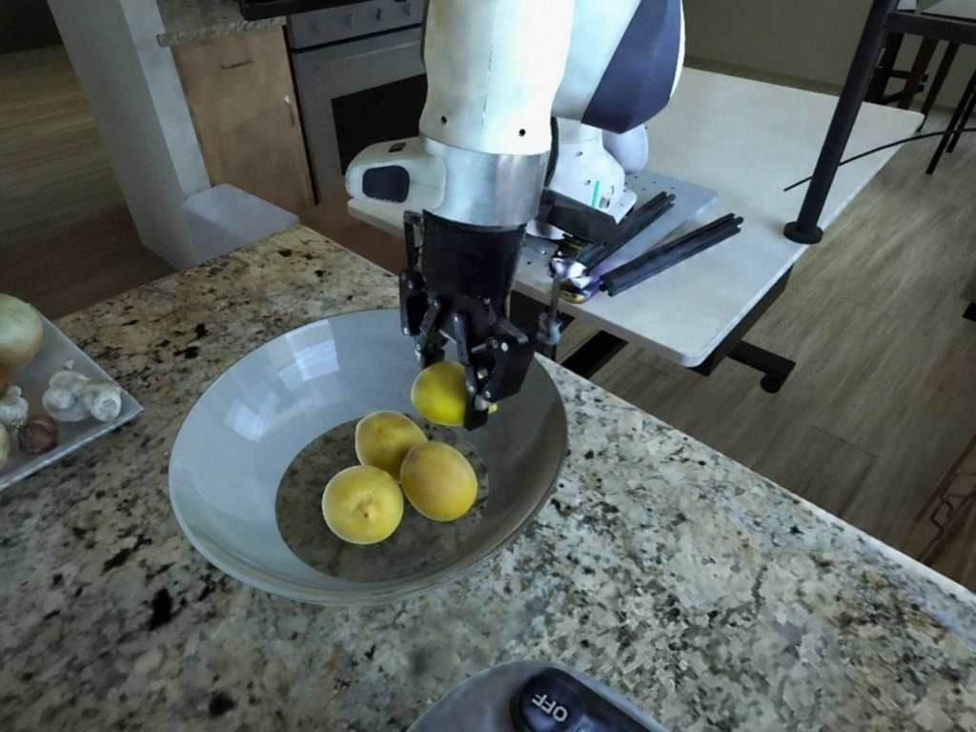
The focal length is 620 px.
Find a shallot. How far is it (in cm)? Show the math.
Location: (37, 429)
Edges: (32, 415), (42, 453)
Size in pixels = √((42 - 32)² + (453 - 415)²) = 39 px
Actual size ≈ 3.5 cm
Distance = focal length · actual size / size in pixels = 620 · 3.5 / 39 = 55.6 cm
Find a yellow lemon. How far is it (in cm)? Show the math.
Location: (444, 377)
Edges: (435, 422), (443, 361)
Size in pixels = √((443 - 435)² + (422 - 361)²) = 62 px
Actual size ≈ 5.1 cm
Distance = focal length · actual size / size in pixels = 620 · 5.1 / 62 = 51.0 cm
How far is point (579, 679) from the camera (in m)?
0.30
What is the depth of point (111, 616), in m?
0.46
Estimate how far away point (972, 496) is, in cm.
90.8
